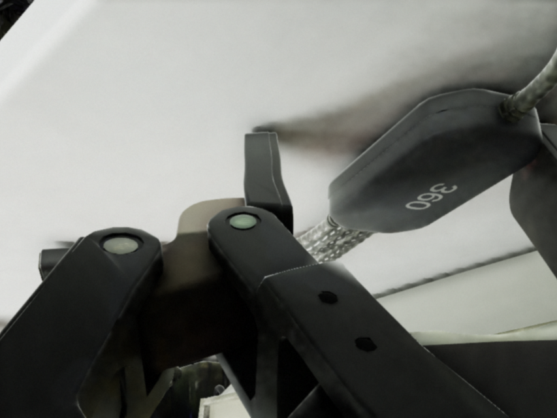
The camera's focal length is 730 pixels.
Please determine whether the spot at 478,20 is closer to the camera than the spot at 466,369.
Nope
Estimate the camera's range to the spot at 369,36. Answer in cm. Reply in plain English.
In camera coordinates, the spot at 369,36 has a depth of 12.6cm.
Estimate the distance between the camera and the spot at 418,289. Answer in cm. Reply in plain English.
The distance between the lens and the spot at 418,289 is 26.3cm.
